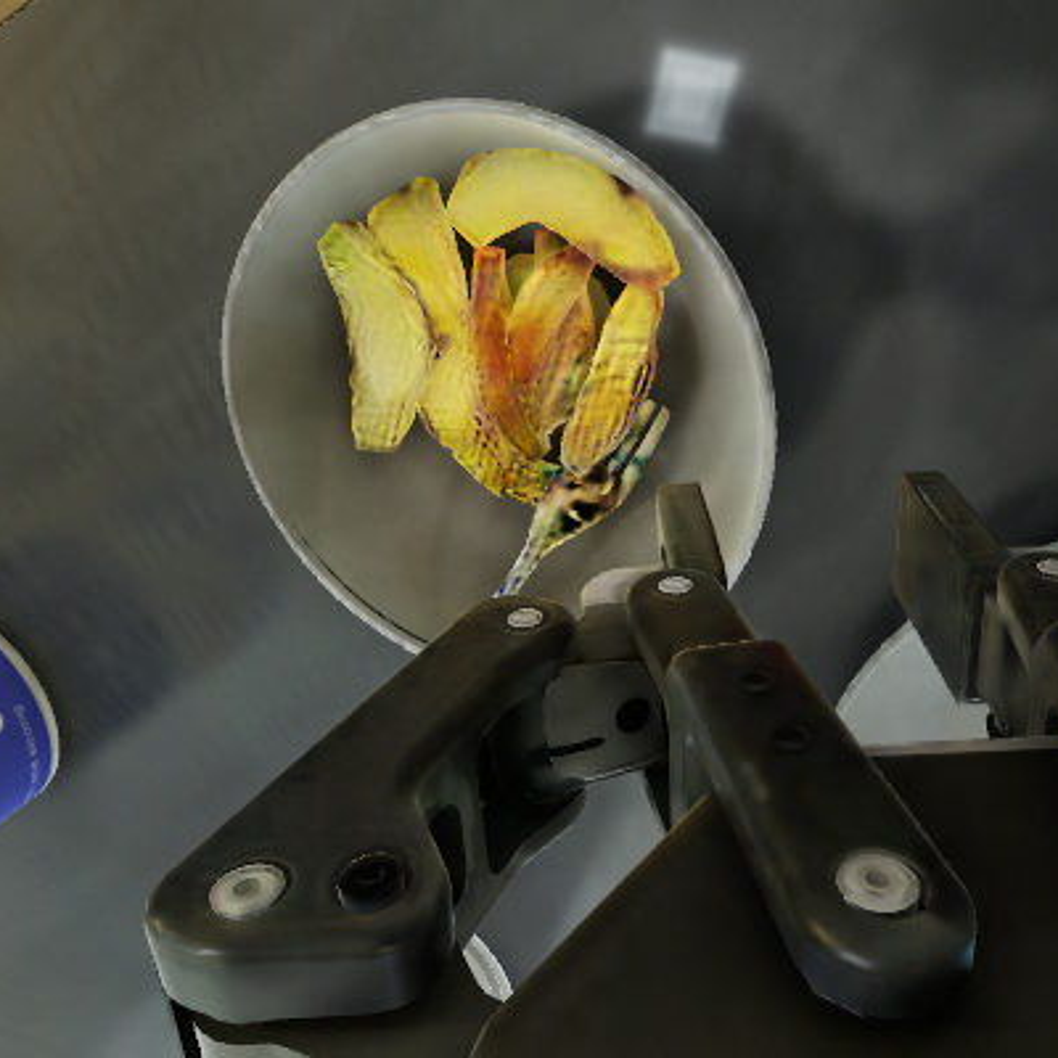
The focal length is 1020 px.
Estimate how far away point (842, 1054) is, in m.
0.07
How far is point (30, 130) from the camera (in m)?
0.33
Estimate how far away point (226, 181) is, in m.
0.31
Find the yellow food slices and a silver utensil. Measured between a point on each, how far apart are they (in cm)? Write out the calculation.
Yellow food slices: at (511, 368), depth ~ 27.0 cm
Silver utensil: at (562, 509), depth ~ 27.2 cm
Offset in the image plane ~ 3.9 cm
Depth offset = 27.2 - 27.0 = 0.2 cm
Distance = sqrt(offset in the image plane**2 + depth offset**2) = sqrt(3.9**2 + 0.2**2) = 3.9 cm
